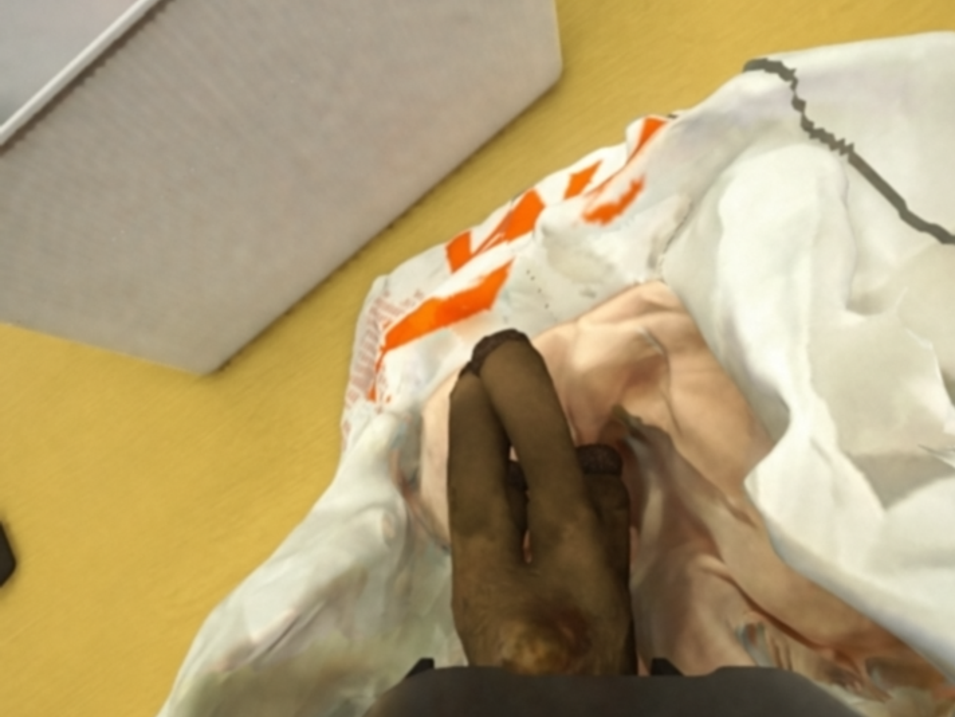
For the fingers to line up with the surface at (x=240, y=30), the hand should shift 130 millimeters to the left.
Lining up the fingers on the surface at (x=378, y=561) means moving them 61 millimeters to the left and 14 millimeters up.
Getting the TCP in line with the surface at (x=495, y=532) takes 14 millimeters to the left and 43 millimeters up.
The up/down offset of the surface at (x=240, y=30) from the tool axis, in the gripper's frame, is 233 millimeters up.
